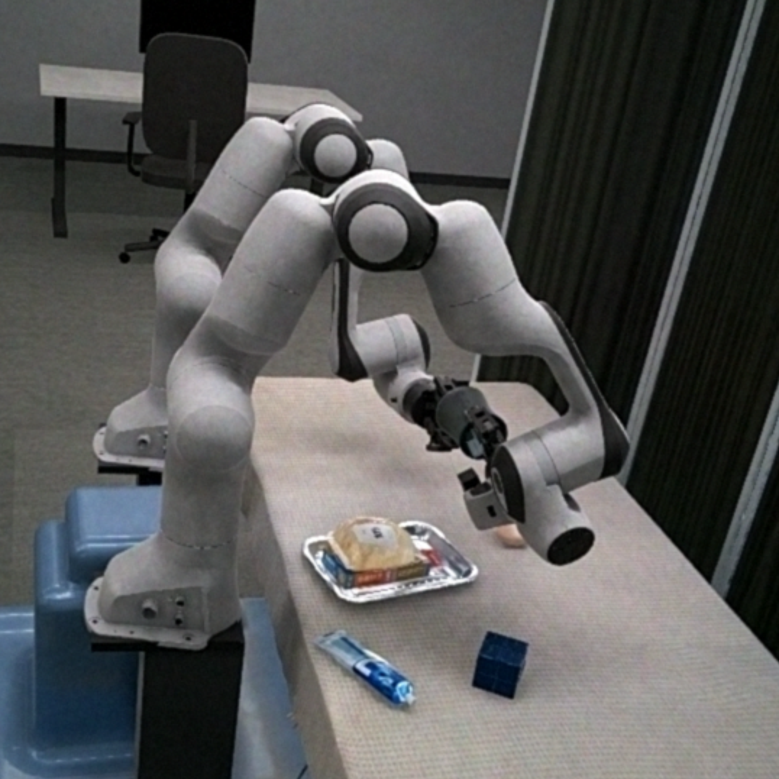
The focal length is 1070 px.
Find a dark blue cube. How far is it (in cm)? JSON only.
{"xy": [494, 662], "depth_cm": 146.3}
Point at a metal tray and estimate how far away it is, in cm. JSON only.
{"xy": [455, 577], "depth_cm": 173.5}
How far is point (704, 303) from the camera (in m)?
2.406
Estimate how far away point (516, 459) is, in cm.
139.1
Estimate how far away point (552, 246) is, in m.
2.622
